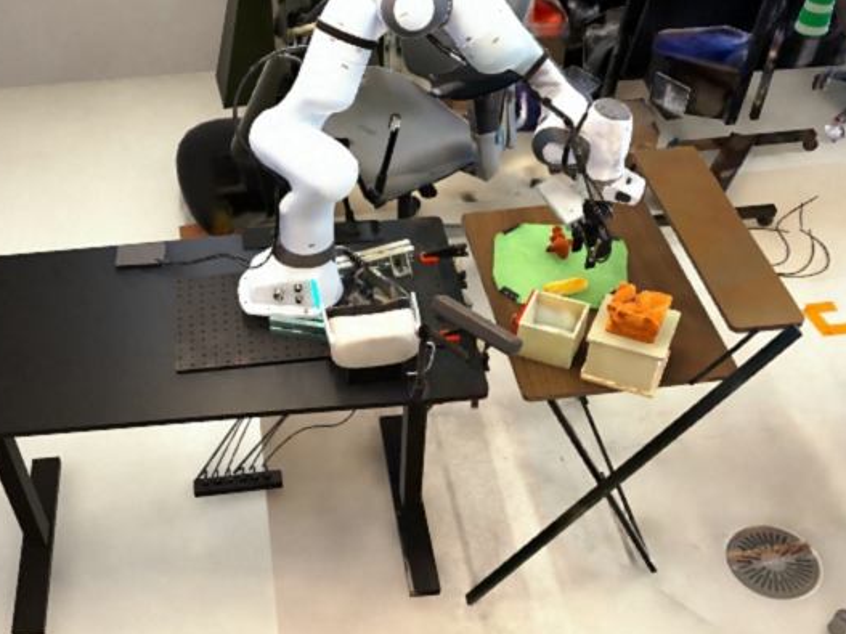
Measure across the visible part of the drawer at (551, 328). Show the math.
Physical size ≈ 14.9 cm
Endpoints: (512, 318), (582, 337)
Apparent size = √((582 − 512)² + (337 − 318)²) = 73 px
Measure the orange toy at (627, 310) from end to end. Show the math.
Physical size ≈ 10.5 cm
Endpoints: (608, 305), (662, 321)
Apparent size = √((662 − 608)² + (321 − 305)²) = 56 px
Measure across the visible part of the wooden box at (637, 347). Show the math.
Physical size ≈ 15.6 cm
Endpoints: (589, 333), (669, 356)
Apparent size = √((669 − 589)² + (356 − 333)²) = 83 px
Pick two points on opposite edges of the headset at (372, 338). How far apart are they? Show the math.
Physical size ≈ 12.0 cm
Endpoints: (368, 305), (376, 365)
Apparent size = √((376 − 368)² + (365 − 305)²) = 61 px
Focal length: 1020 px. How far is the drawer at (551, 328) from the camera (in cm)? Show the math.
Depth = focal length × physical size / apparent size = 1020 × 14.9 / 73 = 208.2 cm
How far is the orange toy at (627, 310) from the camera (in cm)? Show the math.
Depth = focal length × physical size / apparent size = 1020 × 10.5 / 56 = 191.2 cm
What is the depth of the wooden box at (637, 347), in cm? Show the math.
Depth = focal length × physical size / apparent size = 1020 × 15.6 / 83 = 191.7 cm
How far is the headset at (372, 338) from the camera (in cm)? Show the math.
Depth = focal length × physical size / apparent size = 1020 × 12.0 / 61 = 200.7 cm
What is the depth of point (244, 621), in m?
2.573
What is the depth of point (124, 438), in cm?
301.3
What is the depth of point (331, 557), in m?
2.687
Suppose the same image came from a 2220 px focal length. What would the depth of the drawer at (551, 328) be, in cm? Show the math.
Depth = focal length × physical size / apparent size = 2220 × 14.9 / 73 = 453.1 cm
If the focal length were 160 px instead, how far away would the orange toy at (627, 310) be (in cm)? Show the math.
Depth = focal length × physical size / apparent size = 160 × 10.5 / 56 = 30.0 cm
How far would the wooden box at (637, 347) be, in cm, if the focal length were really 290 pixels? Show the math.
Depth = focal length × physical size / apparent size = 290 × 15.6 / 83 = 54.5 cm
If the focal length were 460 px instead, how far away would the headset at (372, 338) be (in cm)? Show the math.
Depth = focal length × physical size / apparent size = 460 × 12.0 / 61 = 90.5 cm
